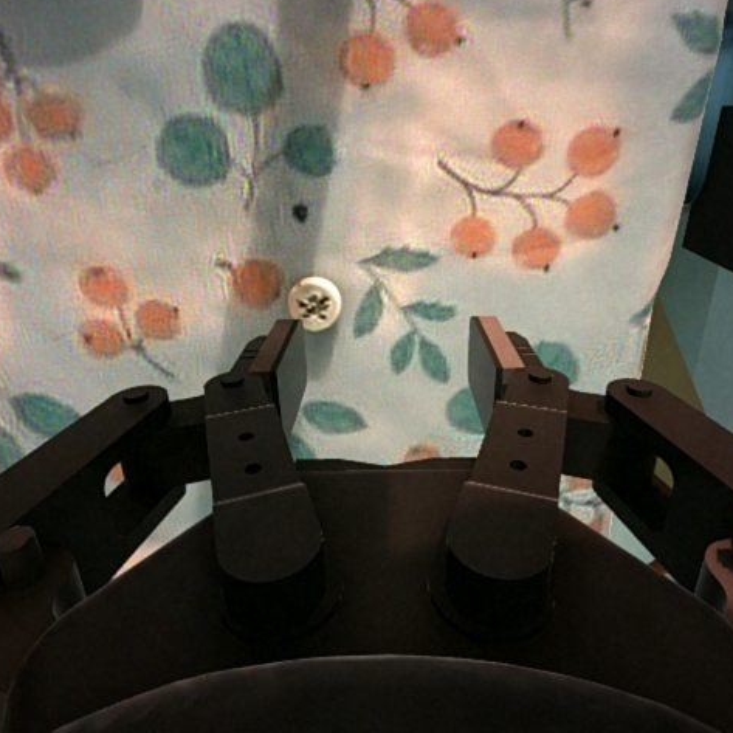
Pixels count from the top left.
Image vertical correction to aim the fingers at the spot at (225, 227) - Up.
the spot at (225, 227) along-axis offset from the gripper tips - 0.100 meters.
the spot at (225, 227) sideways correction - Left by 0.072 meters.
